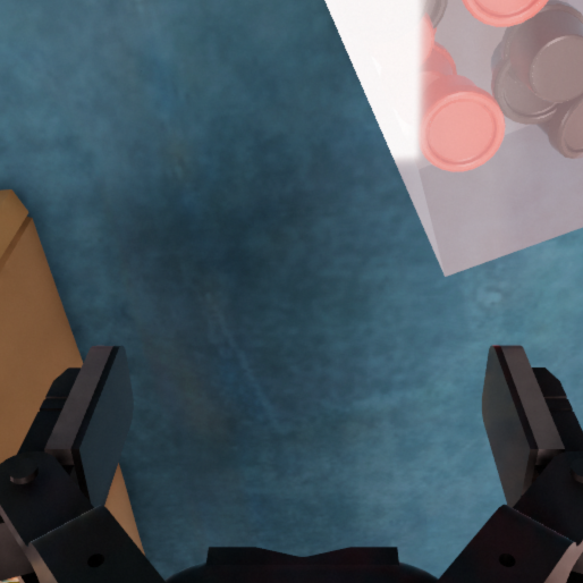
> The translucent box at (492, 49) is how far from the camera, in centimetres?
around 21.5 cm
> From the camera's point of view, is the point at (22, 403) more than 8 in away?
yes
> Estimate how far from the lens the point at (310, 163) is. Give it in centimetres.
around 33.2 cm
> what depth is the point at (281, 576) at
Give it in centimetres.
around 11.6 cm
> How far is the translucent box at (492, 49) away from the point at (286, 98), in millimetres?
around 117 mm
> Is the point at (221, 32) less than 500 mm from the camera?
yes
